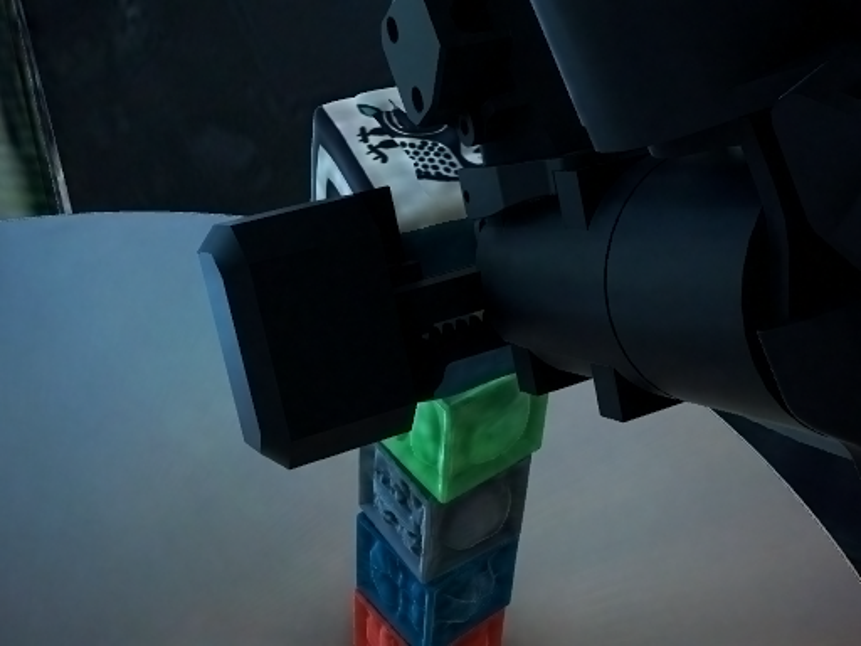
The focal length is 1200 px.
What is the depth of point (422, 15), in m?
0.26
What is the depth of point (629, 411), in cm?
26.7
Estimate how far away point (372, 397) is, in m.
0.29
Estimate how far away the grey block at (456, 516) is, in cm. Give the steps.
Physical span ≈ 7.4 cm
Endpoints: (361, 508), (522, 523)
Span in the image = √((522 − 361)² + (523 − 508)²) = 162 px
Distance from the camera = focal length × physical span ÷ span in the image = 1200 × 7.4 ÷ 162 = 54.8 cm
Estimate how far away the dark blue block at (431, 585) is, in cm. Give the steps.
Physical span ≈ 7.5 cm
Endpoints: (356, 574), (510, 597)
Span in the image = √((510 − 356)² + (597 − 574)²) = 156 px
Distance from the camera = focal length × physical span ÷ span in the image = 1200 × 7.5 ÷ 156 = 57.7 cm
